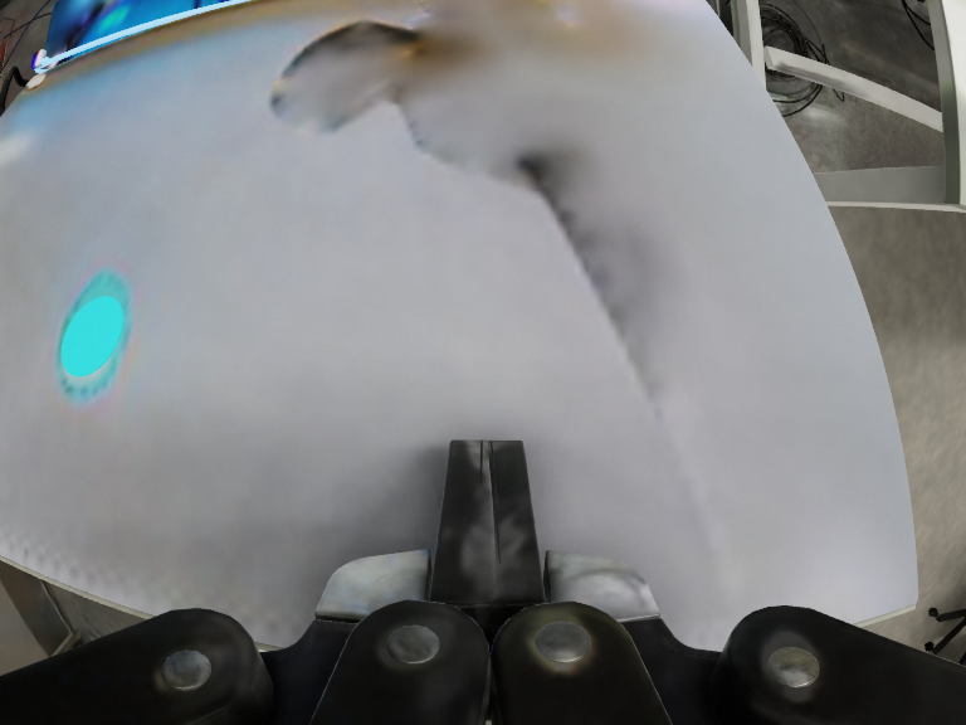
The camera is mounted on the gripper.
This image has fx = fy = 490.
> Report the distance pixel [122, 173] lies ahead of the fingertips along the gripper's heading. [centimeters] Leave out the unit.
6.8
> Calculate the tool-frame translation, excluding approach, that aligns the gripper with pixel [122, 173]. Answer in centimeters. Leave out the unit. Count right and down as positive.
[-12.2, -7.0]
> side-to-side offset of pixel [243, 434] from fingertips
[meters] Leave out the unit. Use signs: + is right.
-0.049
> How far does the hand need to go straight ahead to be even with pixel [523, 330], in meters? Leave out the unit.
0.026
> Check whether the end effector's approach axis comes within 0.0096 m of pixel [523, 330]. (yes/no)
no
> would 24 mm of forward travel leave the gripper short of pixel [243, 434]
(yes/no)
no
